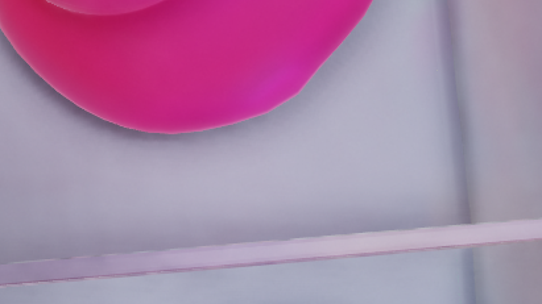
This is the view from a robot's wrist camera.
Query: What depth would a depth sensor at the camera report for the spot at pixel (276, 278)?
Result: 18.7 cm.
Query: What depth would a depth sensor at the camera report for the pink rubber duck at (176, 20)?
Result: 16.1 cm.
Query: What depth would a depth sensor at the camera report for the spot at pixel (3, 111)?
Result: 18.2 cm.
